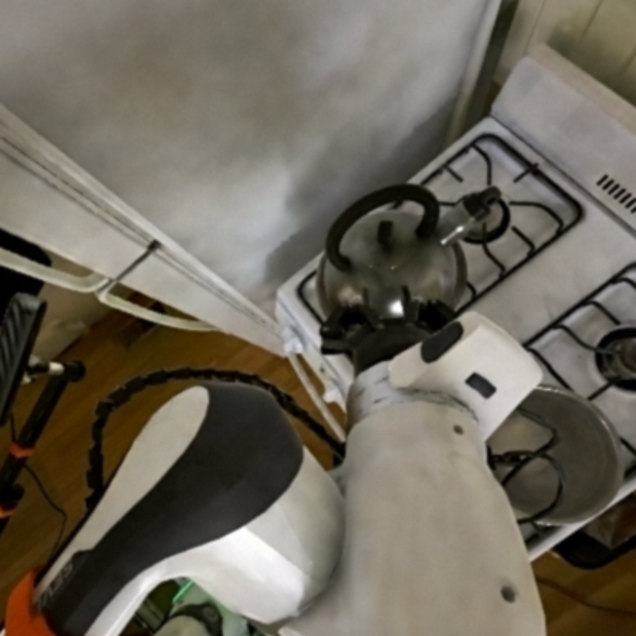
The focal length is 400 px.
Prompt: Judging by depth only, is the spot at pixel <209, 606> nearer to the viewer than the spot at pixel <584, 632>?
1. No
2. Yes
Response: 2.

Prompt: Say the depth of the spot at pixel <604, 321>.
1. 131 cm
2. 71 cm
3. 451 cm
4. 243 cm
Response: 2.

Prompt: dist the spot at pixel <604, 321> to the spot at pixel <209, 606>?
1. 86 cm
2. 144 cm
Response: 1.

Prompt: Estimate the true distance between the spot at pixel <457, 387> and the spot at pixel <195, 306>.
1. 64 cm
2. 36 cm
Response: 1.

